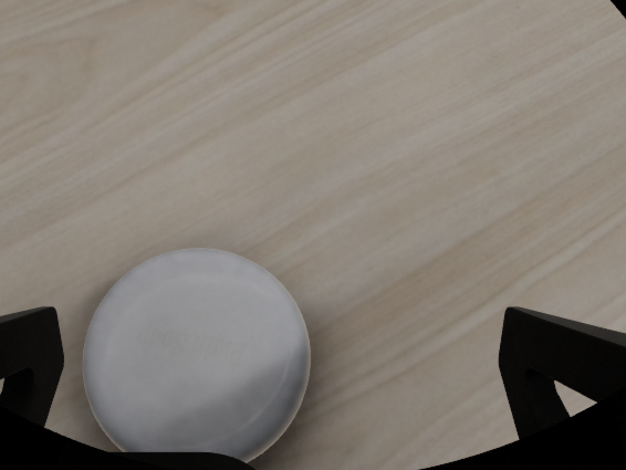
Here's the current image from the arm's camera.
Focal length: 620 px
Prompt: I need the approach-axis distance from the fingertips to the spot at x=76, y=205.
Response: 9.8 cm more.

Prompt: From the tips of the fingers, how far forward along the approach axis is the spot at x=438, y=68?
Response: Roughly 14.1 cm.

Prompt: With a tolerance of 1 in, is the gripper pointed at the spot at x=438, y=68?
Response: no

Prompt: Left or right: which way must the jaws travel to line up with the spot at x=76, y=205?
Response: Left, that's it.

